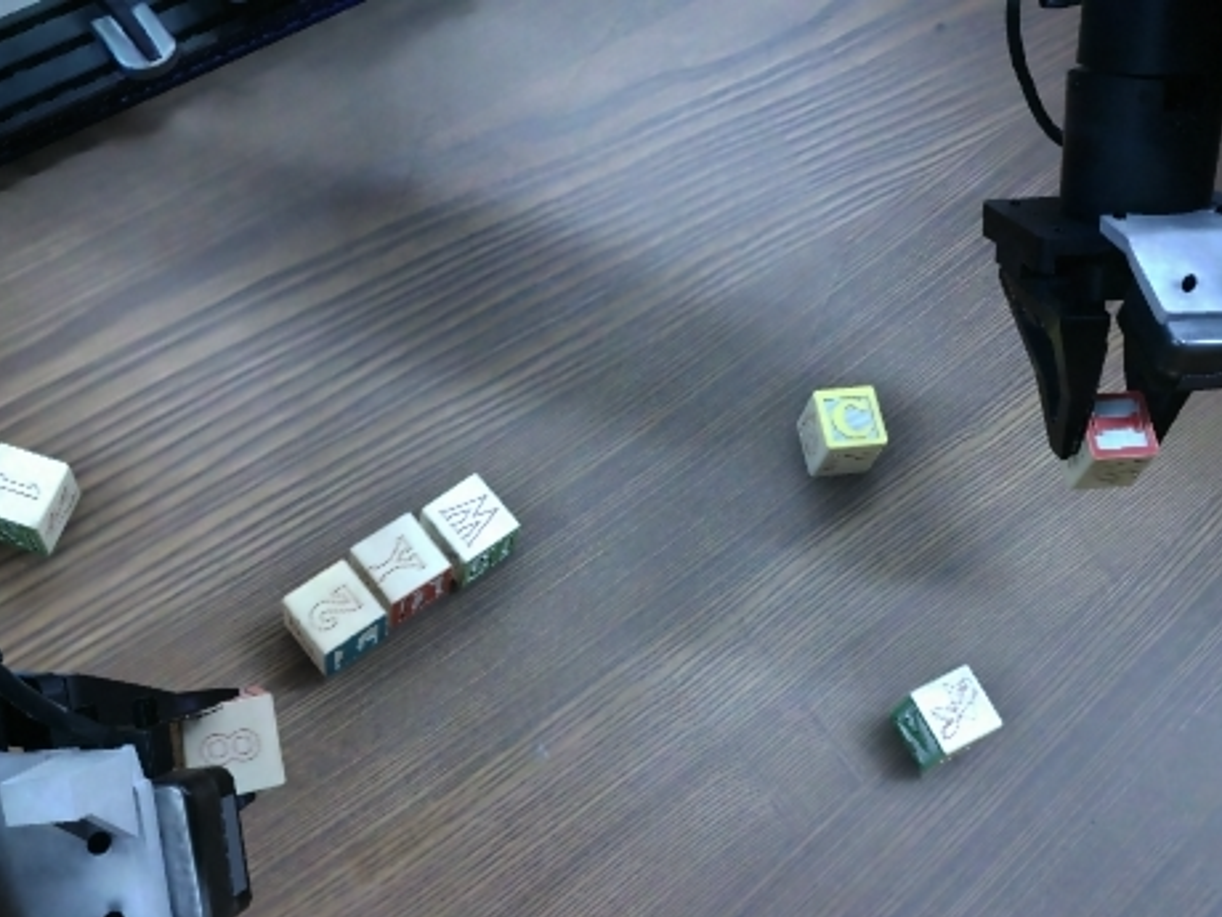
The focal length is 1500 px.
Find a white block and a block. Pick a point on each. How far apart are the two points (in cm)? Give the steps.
White block: at (962, 711), depth ~ 63.2 cm
Block: at (830, 415), depth ~ 68.1 cm
Gap across the image ~ 13.7 cm
Depth gap = 68.1 - 63.2 = 4.9 cm
Total distance = sqrt(gap across the image**2 + depth gap**2) = sqrt(13.7**2 + 4.9**2) = 14.5 cm
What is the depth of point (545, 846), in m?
0.61
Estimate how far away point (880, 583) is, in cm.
68.3
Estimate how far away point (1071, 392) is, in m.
0.59
